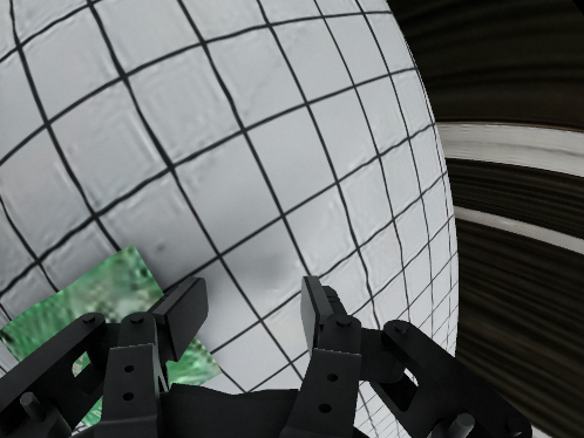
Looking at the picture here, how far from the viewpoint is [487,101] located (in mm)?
279

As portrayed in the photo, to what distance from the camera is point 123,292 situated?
9.6cm

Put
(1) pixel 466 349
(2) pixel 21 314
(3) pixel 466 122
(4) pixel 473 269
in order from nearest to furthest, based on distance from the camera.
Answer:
(2) pixel 21 314, (3) pixel 466 122, (1) pixel 466 349, (4) pixel 473 269

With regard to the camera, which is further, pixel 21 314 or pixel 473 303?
pixel 473 303

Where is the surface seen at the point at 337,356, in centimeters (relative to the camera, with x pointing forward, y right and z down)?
(5.6, 1.1, 3.2)

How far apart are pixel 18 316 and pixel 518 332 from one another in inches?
35.91

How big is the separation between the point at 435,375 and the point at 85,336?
0.10 metres

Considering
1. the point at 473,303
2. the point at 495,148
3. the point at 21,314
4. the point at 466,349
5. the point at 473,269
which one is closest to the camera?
the point at 21,314

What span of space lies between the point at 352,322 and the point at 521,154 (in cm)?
37.1

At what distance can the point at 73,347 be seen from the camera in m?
0.05

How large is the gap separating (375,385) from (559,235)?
82.6 centimetres

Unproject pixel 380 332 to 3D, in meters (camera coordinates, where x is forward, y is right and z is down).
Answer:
(0.081, 0.031, 0.038)

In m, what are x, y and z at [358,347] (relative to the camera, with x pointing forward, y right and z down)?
(0.067, 0.019, 0.035)

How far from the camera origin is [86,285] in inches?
3.45

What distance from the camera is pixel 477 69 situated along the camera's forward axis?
271mm

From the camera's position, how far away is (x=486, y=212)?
2.253ft

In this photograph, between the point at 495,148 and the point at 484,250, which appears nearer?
the point at 495,148

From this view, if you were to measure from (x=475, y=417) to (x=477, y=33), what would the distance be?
43.4 cm

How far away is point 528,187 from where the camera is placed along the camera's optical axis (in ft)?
1.13

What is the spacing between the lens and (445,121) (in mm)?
352

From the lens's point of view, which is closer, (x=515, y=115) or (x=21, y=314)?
(x=21, y=314)

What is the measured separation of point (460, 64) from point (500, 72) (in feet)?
0.21

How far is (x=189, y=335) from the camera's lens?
96 mm
